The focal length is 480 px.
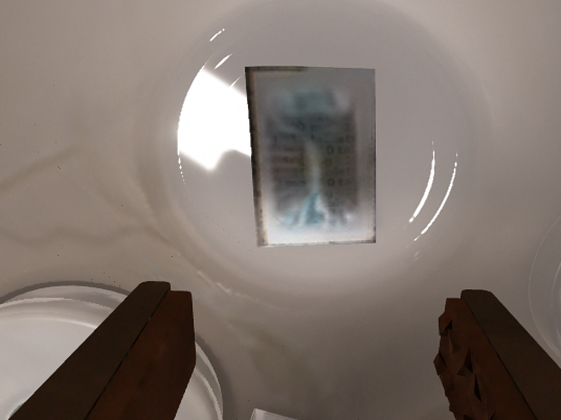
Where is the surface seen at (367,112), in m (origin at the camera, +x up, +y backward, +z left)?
(0.026, -0.126, -0.023)

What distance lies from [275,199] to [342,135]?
2.6cm

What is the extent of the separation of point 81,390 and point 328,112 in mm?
95

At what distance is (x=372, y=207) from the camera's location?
0.438ft

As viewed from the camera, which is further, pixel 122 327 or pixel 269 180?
pixel 269 180

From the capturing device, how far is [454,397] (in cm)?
5.7

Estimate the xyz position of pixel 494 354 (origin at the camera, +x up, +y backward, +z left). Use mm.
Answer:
(-16, -51, -24)

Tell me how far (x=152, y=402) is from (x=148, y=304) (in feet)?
0.046

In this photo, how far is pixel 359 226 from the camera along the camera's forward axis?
136mm

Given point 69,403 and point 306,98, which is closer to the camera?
point 69,403

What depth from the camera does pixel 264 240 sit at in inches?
5.47

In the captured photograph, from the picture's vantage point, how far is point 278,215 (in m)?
0.136

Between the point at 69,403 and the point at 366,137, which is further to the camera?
the point at 366,137

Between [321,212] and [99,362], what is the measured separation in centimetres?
9.0

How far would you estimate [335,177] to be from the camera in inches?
5.12

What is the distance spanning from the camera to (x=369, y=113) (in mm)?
126

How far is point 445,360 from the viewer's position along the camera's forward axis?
6.3cm
